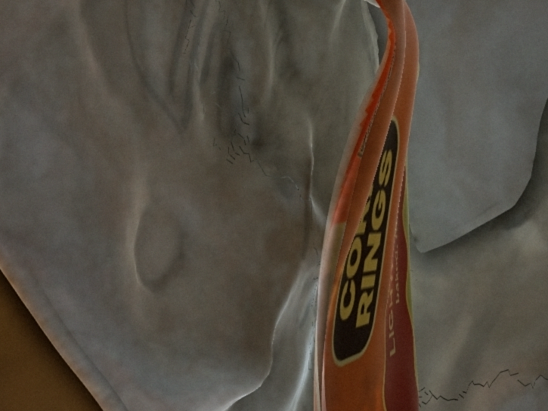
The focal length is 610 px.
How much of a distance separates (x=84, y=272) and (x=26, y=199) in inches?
0.92

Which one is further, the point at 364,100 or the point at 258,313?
the point at 258,313

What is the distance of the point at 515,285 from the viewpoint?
0.909 feet

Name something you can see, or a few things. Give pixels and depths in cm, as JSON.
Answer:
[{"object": "orange packet", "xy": [382, 364], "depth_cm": 16.2}]

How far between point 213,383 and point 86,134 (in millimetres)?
79

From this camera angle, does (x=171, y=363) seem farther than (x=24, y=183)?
Yes

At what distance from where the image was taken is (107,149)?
144 millimetres

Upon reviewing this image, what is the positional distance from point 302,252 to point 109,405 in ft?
0.27

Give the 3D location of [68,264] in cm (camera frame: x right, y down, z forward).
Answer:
(-4.7, 1.4, 14.2)

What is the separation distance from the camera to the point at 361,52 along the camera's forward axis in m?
0.27

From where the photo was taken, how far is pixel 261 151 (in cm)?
21.3

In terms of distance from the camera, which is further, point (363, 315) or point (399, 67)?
point (363, 315)

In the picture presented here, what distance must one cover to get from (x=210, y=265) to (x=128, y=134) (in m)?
0.05

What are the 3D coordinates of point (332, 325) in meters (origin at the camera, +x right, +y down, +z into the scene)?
(0.013, 0.027, 0.135)

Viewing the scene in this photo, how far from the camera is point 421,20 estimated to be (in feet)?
0.97

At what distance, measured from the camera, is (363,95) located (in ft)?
0.89

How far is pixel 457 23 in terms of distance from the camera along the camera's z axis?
0.968ft

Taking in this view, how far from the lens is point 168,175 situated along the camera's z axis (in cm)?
17.7
